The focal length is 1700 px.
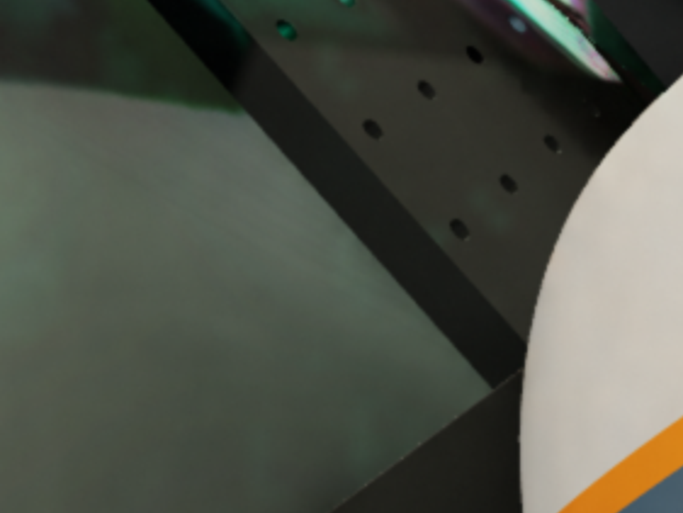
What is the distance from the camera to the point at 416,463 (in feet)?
0.842

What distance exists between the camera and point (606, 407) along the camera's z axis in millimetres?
205

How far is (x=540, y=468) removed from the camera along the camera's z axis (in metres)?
0.213

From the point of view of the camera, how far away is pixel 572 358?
0.712ft

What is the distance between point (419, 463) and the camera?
0.840ft

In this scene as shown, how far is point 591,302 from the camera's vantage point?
21.9 cm

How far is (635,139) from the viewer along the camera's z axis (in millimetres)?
236

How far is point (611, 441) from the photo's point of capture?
20.1 centimetres

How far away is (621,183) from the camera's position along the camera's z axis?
230mm
